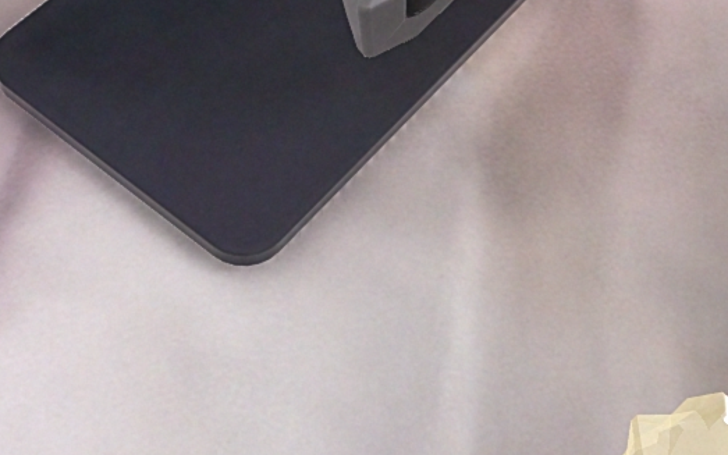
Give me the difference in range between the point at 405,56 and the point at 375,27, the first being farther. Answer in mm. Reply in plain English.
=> by 49 millimeters
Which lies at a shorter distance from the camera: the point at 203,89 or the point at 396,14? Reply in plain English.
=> The point at 396,14 is closer.
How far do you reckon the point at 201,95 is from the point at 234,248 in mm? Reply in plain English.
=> Roughly 39 millimeters in a straight line.
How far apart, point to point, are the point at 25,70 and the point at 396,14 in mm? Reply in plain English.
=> approx 90 millimeters
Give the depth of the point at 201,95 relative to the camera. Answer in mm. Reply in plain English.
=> 283 millimeters or so.
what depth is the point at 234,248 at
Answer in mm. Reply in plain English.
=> Approximately 266 millimeters.
